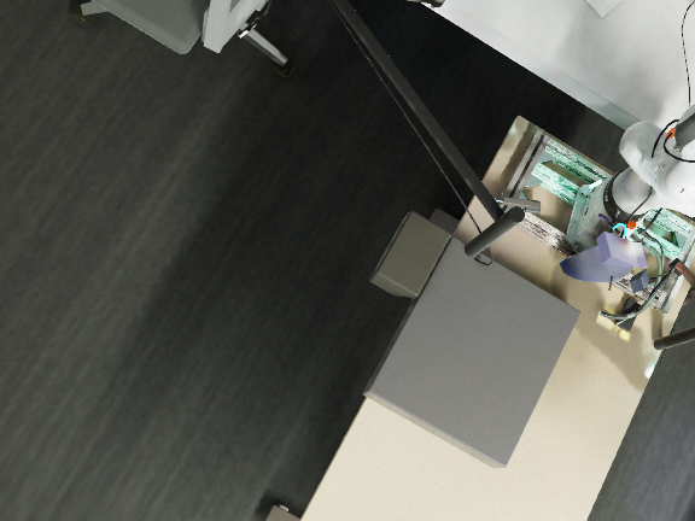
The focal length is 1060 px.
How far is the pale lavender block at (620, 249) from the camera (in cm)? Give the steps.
Physical span ≈ 10.4 cm
Edge pixels: (598, 247), (644, 252)
Apparent span = √((644 − 598)² + (252 − 247)²) = 46 px
Depth = focal length × physical span ÷ apparent span = 1060 × 10.4 ÷ 46 = 239.7 cm
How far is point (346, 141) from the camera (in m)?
3.55
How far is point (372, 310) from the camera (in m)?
3.46
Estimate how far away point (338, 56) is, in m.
3.60
